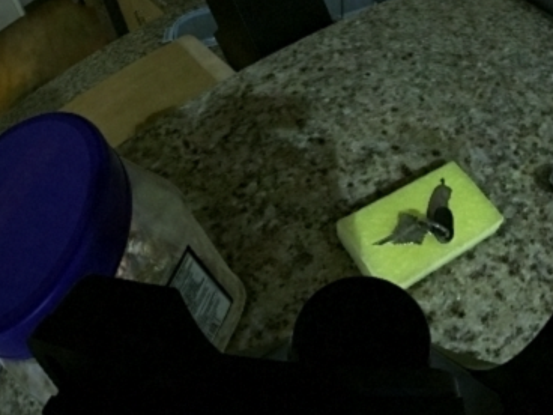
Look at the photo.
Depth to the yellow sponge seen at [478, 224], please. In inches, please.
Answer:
about 10.4 inches
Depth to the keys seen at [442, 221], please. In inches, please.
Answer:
about 10.5 inches
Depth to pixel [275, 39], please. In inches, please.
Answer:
about 19.1 inches
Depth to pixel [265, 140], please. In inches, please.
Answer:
about 14.5 inches
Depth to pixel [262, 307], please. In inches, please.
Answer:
about 11.1 inches
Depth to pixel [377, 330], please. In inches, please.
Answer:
about 4.1 inches
